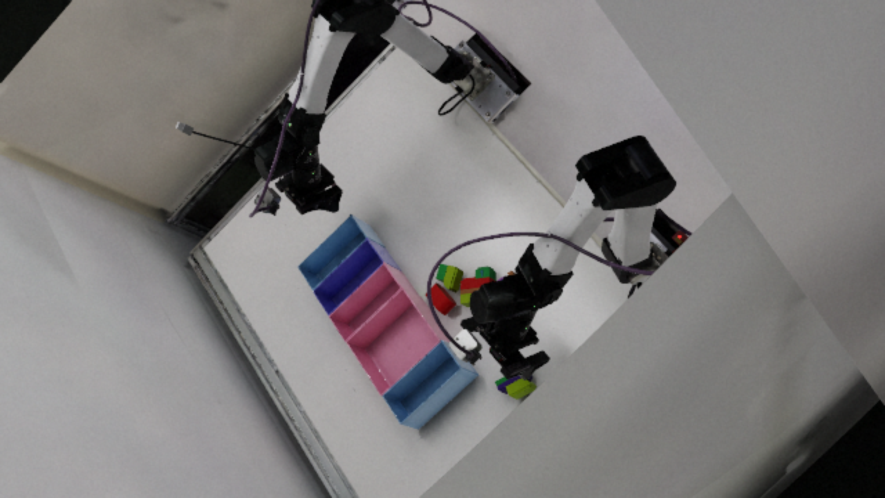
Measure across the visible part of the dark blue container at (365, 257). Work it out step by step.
Physical size: about 18.0 cm
Opposite edges: (316, 298), (387, 251)
Size in the image = sqrt((387 - 316)^2 + (298 - 251)^2) = 85 px
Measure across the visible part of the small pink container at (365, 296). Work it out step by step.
Physical size: about 18.1 cm
Opposite edges: (333, 322), (405, 275)
Size in the image = sqrt((405 - 333)^2 + (322 - 275)^2) = 86 px
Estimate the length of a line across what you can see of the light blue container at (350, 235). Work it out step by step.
Physical size: about 18.1 cm
Opposite edges: (301, 273), (371, 228)
Size in the image = sqrt((371 - 301)^2 + (273 - 228)^2) = 83 px
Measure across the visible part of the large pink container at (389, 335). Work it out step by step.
Physical size: about 13.2 cm
Opposite edges: (375, 314), (415, 364)
Size in the image = sqrt((415 - 375)^2 + (364 - 314)^2) = 64 px
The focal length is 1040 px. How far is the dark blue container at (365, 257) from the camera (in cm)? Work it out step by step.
Depth = focal length * physical size / size in the image = 1040 * 18.0 / 85 = 220.2 cm
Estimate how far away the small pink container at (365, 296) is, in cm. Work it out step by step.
Depth = focal length * physical size / size in the image = 1040 * 18.1 / 86 = 218.9 cm
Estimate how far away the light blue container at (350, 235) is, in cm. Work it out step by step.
Depth = focal length * physical size / size in the image = 1040 * 18.1 / 83 = 226.8 cm
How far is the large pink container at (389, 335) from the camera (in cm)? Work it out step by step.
Depth = focal length * physical size / size in the image = 1040 * 13.2 / 64 = 214.5 cm
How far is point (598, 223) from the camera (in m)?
1.614
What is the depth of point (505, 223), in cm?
211.8
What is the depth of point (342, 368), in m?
2.205
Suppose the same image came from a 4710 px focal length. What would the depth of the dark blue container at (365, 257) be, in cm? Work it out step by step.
Depth = focal length * physical size / size in the image = 4710 * 18.0 / 85 = 997.4 cm
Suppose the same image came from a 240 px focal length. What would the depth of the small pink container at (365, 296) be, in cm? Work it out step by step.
Depth = focal length * physical size / size in the image = 240 * 18.1 / 86 = 50.5 cm
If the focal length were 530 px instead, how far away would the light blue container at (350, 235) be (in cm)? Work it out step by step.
Depth = focal length * physical size / size in the image = 530 * 18.1 / 83 = 115.6 cm
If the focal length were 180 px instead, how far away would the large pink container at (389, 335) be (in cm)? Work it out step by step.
Depth = focal length * physical size / size in the image = 180 * 13.2 / 64 = 37.1 cm
